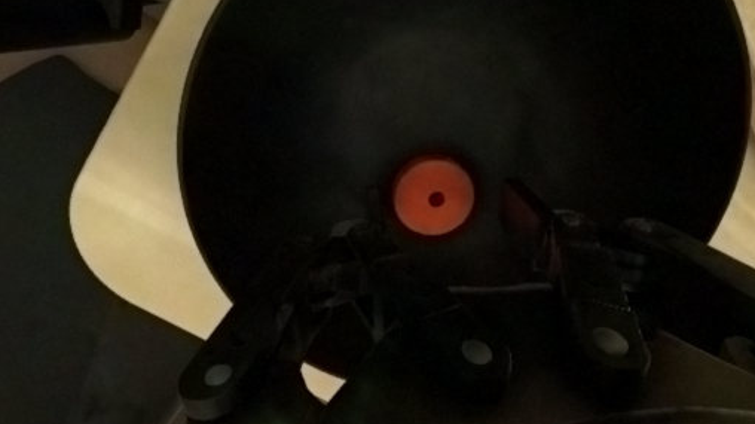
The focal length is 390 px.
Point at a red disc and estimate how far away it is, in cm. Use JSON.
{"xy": [430, 217], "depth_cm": 17.9}
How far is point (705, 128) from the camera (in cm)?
12.5
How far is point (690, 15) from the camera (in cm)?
11.2
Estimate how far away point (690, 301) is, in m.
0.10
